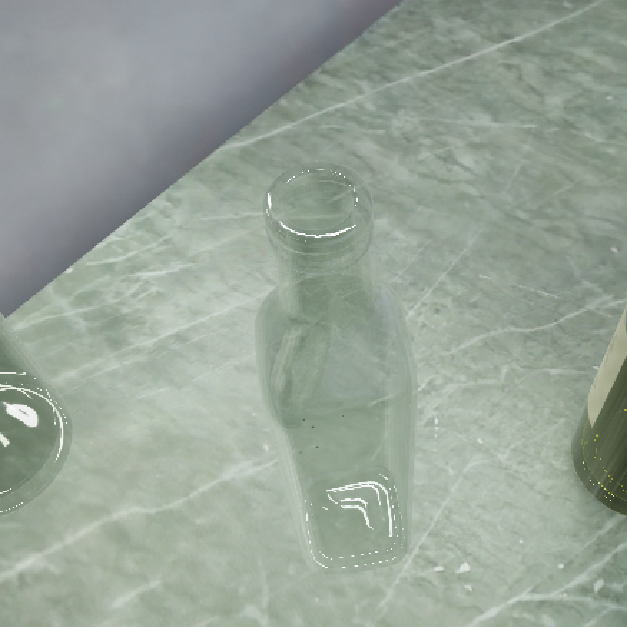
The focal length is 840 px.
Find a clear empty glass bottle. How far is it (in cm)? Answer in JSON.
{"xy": [321, 218], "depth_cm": 24.8}
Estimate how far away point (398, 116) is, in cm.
60.0
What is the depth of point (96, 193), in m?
0.578
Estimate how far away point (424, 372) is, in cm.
49.1
